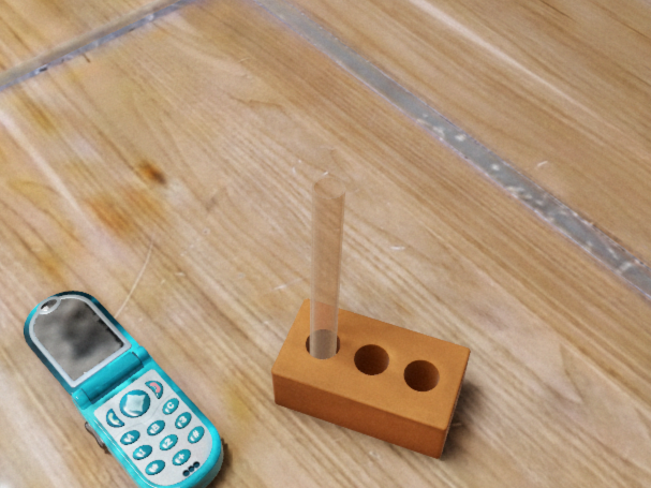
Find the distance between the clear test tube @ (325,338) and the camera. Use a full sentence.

Measured from the camera, the clear test tube @ (325,338) is 463 mm away.

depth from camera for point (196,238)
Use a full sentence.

Point (196,238) lies at roughly 571 mm from the camera.

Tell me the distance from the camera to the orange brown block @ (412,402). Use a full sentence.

The orange brown block @ (412,402) lies at roughly 453 mm from the camera.

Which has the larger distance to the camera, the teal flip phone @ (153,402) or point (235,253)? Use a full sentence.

In this photo, of the teal flip phone @ (153,402) and point (235,253), the more distant one is point (235,253).

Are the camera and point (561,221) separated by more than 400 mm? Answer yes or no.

yes

